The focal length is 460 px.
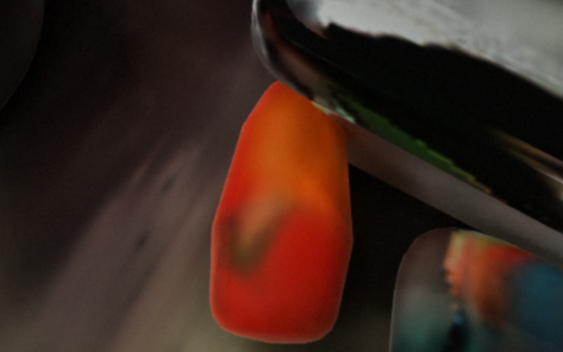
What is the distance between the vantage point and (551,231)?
0.12 m

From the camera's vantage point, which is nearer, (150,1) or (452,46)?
(452,46)

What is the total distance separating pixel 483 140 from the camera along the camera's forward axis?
7.9 centimetres

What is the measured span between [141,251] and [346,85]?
8.8 cm

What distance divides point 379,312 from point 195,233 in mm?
60

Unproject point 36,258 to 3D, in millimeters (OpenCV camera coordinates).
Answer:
(-72, 24, 136)

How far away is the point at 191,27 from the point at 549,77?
125 millimetres

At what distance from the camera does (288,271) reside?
10.2 centimetres

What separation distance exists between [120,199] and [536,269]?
0.12m

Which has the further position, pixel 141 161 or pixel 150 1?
pixel 150 1

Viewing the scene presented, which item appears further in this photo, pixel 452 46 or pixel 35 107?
pixel 35 107

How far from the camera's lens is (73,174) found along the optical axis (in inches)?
5.79

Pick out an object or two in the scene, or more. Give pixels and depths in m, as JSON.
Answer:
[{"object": "red-orange toy", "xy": [261, 281], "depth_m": 0.102}]

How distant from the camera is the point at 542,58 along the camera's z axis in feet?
0.30

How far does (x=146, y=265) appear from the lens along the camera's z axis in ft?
0.45

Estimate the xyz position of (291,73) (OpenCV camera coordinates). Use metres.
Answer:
(0.002, -0.019, 0.087)

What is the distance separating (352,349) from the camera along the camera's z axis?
0.436ft

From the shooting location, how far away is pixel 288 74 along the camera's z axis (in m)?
0.09
